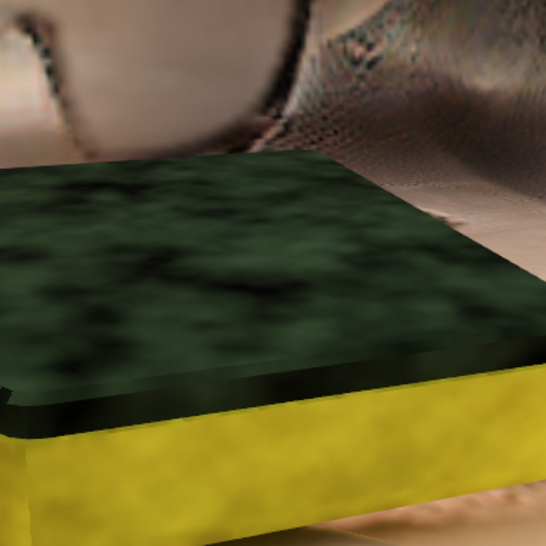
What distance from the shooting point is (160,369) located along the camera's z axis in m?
0.12

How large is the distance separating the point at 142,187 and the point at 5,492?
8.5 cm

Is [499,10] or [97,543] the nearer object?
[97,543]

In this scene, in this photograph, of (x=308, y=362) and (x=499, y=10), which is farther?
(x=499, y=10)

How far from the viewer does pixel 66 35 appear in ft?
0.94

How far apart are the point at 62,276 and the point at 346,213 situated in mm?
49

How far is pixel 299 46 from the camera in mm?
310

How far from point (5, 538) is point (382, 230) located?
0.239ft

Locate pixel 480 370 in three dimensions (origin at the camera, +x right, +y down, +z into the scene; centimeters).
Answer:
(2.3, 1.1, 12.7)

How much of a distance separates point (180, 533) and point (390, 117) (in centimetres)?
20.8

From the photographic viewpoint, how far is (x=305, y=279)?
14.5 cm

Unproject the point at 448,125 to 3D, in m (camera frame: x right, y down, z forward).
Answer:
(0.048, -0.041, 0.309)

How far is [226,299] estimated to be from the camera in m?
0.14

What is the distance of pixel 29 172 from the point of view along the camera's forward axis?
20.2 cm

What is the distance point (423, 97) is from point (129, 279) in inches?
7.32

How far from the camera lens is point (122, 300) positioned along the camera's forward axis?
0.451 ft

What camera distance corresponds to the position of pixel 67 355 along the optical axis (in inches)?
4.79

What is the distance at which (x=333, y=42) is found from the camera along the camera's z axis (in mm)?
313

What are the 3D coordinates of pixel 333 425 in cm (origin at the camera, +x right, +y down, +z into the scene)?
(0.7, 1.6, 12.2)

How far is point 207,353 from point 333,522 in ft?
0.09
